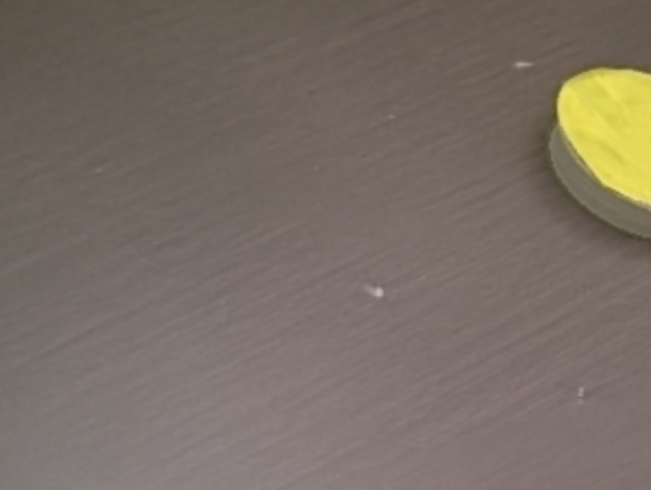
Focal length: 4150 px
### how far is it point (260, 432) to point (90, 11)
In meters, please.
0.24 metres.

### how far is it point (355, 310) to point (410, 334)
In meters, please.
0.02 metres.

### how far is it point (615, 449) to point (308, 31)
In meters, please.
0.25 metres.

### the depth at point (260, 432)? In meters, please.
1.57 metres.

### What's the distance from my viewpoint to point (615, 449)? In meters, please.
1.63 metres.

### Depth estimate for point (308, 31), please. In meters, please.
1.76 metres.

